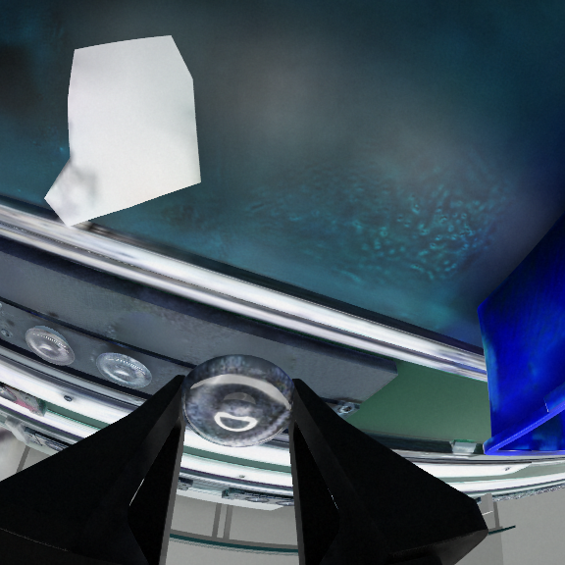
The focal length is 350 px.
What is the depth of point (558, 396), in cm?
8.7
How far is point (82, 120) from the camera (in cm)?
11.9
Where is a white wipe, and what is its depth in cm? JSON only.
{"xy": [110, 113], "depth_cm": 11.7}
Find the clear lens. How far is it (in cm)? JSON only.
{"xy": [239, 400], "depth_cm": 10.2}
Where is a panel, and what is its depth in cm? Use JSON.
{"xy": [36, 406], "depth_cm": 31.8}
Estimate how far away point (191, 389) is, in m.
0.100
